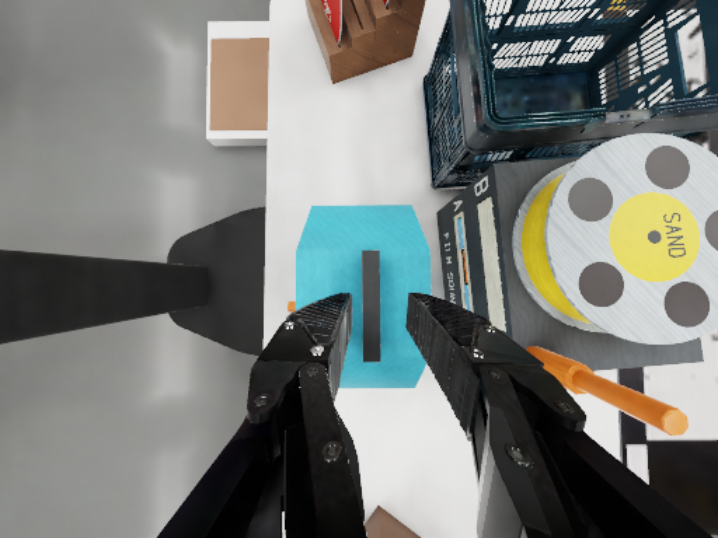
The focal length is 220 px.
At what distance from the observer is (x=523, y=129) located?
22.4cm

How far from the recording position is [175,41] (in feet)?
3.846

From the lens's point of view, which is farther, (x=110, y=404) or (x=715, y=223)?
(x=110, y=404)

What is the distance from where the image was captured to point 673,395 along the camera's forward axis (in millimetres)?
1099

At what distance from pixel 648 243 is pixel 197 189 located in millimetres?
1512

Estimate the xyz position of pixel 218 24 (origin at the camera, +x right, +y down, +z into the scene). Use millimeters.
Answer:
(-721, -1252, 1106)

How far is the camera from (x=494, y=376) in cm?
6.4

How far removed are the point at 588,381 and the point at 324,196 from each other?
37.9 cm

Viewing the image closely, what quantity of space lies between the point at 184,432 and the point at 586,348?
1.613 metres

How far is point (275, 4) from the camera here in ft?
1.293

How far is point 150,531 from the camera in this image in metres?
1.086

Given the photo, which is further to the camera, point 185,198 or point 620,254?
point 185,198

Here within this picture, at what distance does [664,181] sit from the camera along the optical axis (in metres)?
0.174

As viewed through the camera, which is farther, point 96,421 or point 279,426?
point 96,421

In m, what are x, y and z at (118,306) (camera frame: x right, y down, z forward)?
(-0.551, 0.085, 0.496)

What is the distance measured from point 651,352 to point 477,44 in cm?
34.5

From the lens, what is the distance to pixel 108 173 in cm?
114.9
